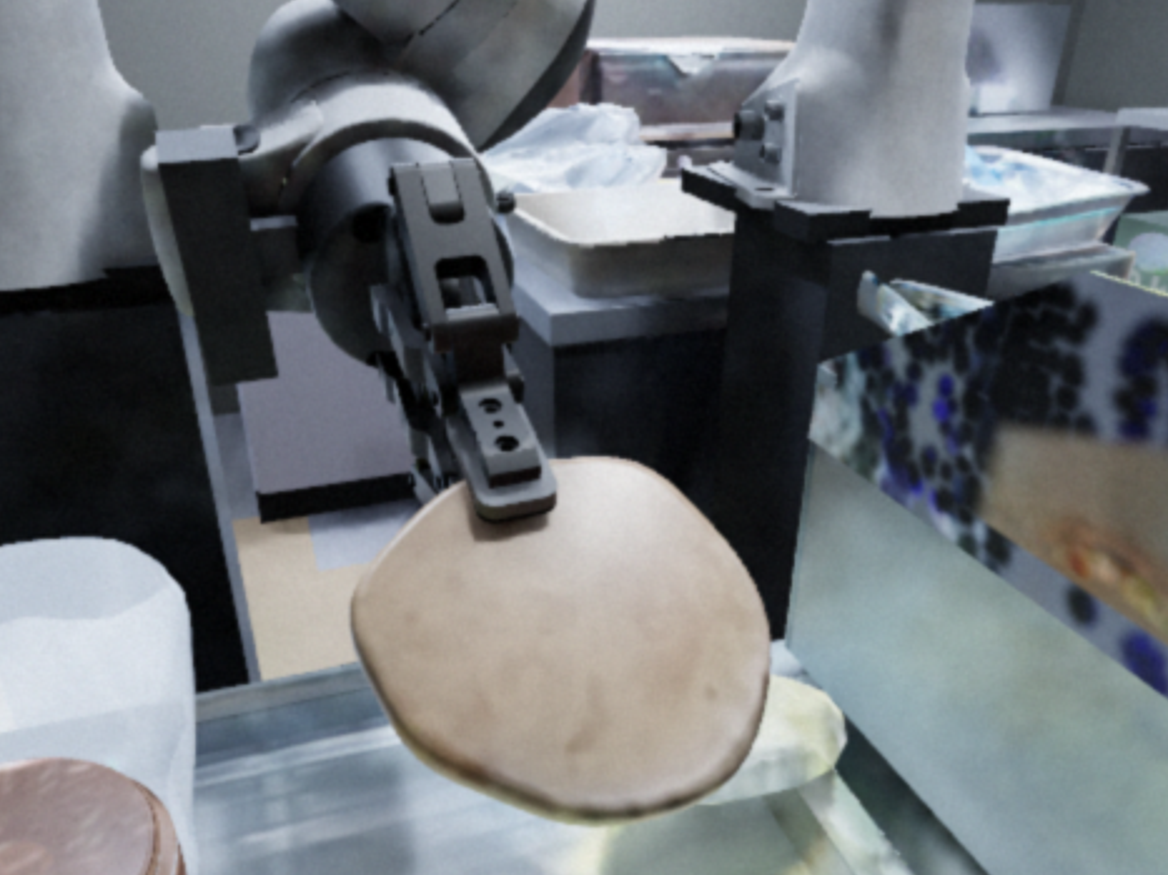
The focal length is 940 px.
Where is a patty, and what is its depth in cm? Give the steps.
Position in the image: (582, 645)
Opposite edges: (376, 696), (761, 599)
Size in pixels = √((761 − 376)² + (696 − 599)²) = 397 px
True size ≈ 10.0 cm
Distance from the camera = focal length × true size ÷ size in pixels = 940 × 10.0 ÷ 397 = 23.7 cm
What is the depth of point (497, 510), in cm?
24.2
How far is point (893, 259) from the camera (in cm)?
66.6
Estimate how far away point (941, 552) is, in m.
0.337
